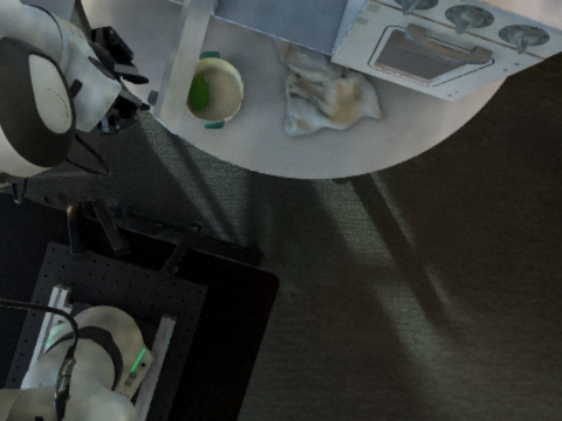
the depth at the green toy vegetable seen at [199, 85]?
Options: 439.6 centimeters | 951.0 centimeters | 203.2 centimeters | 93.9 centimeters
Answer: 93.9 centimeters
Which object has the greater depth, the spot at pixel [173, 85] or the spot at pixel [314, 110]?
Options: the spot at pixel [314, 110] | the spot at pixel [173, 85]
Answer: the spot at pixel [314, 110]
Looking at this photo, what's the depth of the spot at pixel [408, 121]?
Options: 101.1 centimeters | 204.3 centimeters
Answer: 101.1 centimeters
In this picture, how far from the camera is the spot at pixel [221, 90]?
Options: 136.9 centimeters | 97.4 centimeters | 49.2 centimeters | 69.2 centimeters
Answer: 97.4 centimeters
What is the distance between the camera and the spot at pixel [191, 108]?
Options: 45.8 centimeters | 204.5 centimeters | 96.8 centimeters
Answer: 96.8 centimeters
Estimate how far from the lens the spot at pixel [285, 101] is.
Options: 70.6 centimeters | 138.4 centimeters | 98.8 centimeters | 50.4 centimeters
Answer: 98.8 centimeters
